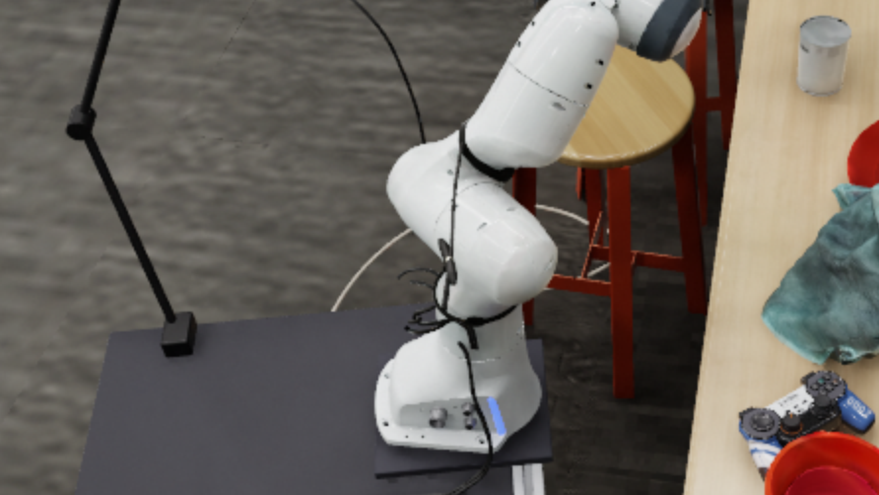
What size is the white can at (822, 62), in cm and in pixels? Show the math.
True size ≈ 11.7 cm
Edges: (819, 96), (827, 16)
Apparent size = √((827 - 819)² + (96 - 16)²) = 80 px
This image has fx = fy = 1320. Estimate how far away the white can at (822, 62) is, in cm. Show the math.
Distance = focal length × true size / apparent size = 1320 × 11.7 / 80 = 193.0 cm
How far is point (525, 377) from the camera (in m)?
1.736
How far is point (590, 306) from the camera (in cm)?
291.2
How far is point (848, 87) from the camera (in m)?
1.958
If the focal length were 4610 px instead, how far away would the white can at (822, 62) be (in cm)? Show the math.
Distance = focal length × true size / apparent size = 4610 × 11.7 / 80 = 674.2 cm
